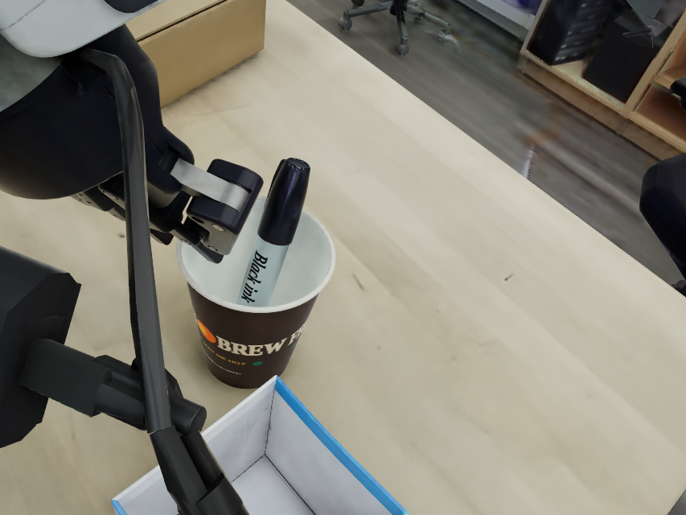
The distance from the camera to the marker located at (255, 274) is 34.1cm.
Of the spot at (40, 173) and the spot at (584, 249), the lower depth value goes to the spot at (40, 173).
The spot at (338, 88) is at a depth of 65.1cm.
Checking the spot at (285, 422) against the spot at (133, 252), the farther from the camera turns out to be the spot at (285, 422).
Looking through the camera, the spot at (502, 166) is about 60.1cm away.
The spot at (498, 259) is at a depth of 49.9cm.
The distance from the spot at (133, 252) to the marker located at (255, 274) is 21.5cm.
